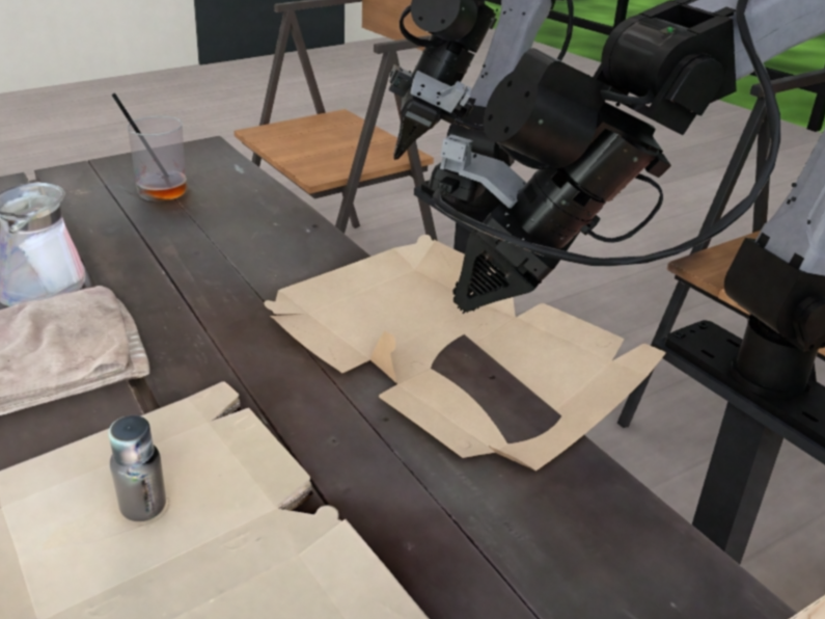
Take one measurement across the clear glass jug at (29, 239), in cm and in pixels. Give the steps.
Real span ≈ 14.7 cm
Edge pixels: (17, 185), (42, 298)
Span in the image = √((42 − 17)² + (298 − 185)²) = 116 px
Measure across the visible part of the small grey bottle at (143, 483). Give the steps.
Real span ≈ 3.9 cm
Edge pixels: (115, 490), (163, 479)
Span in the image = √((163 − 115)² + (490 − 479)²) = 49 px
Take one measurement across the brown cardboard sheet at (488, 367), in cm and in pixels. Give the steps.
Real span ≈ 36.9 cm
Edge pixels: (309, 279), (598, 422)
Span in the image = √((598 − 309)² + (422 − 279)²) = 322 px
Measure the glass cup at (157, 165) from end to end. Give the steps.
Real span ≈ 13.6 cm
Edge pixels: (154, 116), (160, 201)
Span in the image = √((160 − 154)² + (201 − 116)²) = 85 px
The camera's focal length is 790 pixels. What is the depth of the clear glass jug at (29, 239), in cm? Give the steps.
Depth = focal length × real span / span in the image = 790 × 14.7 / 116 = 100.1 cm
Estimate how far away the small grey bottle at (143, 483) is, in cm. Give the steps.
Depth = focal length × real span / span in the image = 790 × 3.9 / 49 = 62.9 cm
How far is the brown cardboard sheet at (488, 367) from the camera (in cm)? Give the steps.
Depth = focal length × real span / span in the image = 790 × 36.9 / 322 = 90.5 cm
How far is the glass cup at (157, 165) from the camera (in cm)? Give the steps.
Depth = focal length × real span / span in the image = 790 × 13.6 / 85 = 126.4 cm
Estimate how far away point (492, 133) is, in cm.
57.8
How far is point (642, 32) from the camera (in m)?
0.576
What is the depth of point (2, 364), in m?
0.837
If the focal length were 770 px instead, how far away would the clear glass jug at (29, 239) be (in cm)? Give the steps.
Depth = focal length × real span / span in the image = 770 × 14.7 / 116 = 97.6 cm
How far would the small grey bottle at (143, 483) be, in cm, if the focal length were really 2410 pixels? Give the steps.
Depth = focal length × real span / span in the image = 2410 × 3.9 / 49 = 191.8 cm
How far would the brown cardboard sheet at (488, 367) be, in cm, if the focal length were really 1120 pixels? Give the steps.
Depth = focal length × real span / span in the image = 1120 × 36.9 / 322 = 128.3 cm
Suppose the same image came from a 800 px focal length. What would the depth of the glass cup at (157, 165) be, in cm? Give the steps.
Depth = focal length × real span / span in the image = 800 × 13.6 / 85 = 128.0 cm
